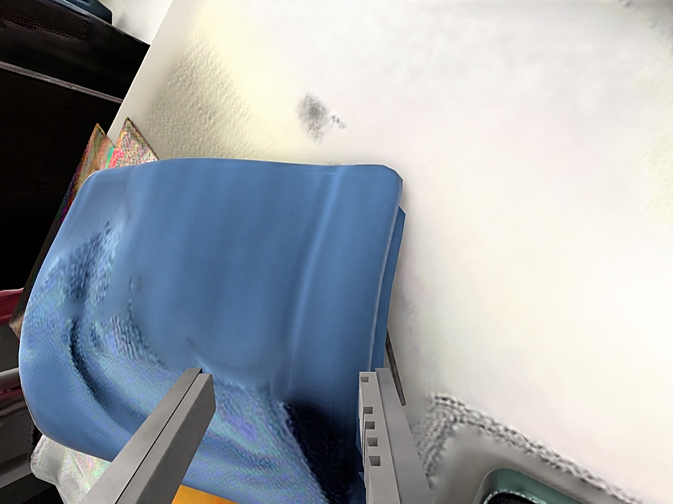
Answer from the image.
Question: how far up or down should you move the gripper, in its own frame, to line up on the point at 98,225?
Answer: up: 2.4 cm

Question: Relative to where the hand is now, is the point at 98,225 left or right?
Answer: left

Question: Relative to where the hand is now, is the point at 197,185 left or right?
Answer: left

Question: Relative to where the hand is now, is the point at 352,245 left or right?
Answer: right

